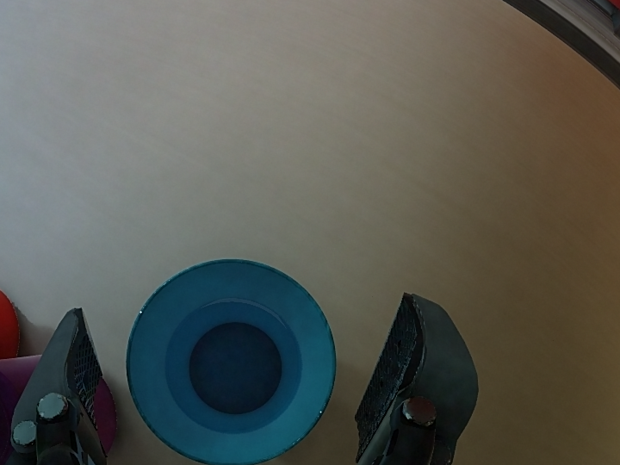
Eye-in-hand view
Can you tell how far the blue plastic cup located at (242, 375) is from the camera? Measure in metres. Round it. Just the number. 0.16
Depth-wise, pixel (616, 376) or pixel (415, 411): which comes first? pixel (415, 411)
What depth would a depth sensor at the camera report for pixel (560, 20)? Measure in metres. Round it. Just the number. 0.39
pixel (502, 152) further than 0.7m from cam no
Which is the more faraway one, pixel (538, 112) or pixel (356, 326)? pixel (538, 112)
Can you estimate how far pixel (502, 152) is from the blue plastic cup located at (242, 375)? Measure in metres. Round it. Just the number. 0.26
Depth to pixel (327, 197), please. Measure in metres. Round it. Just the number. 0.25
